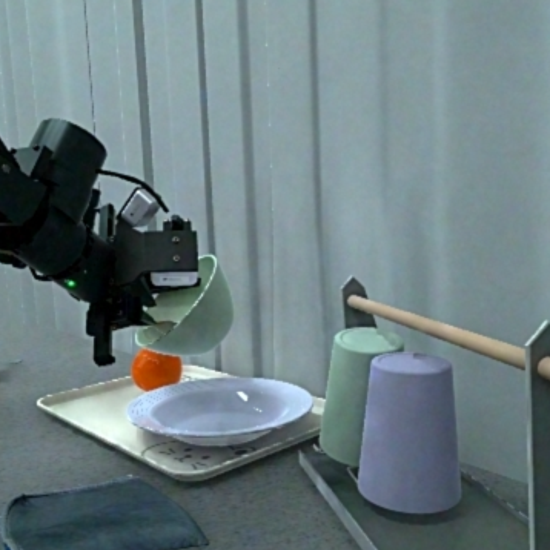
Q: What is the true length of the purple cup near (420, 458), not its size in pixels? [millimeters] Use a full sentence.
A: The overall length of the purple cup near (420, 458) works out to 129 mm.
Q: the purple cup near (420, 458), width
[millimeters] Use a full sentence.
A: From the image, the width of the purple cup near (420, 458) is estimated at 74 mm.
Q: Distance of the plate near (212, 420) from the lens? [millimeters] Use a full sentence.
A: Relative to the camera, the plate near (212, 420) sits at a depth of 760 mm.
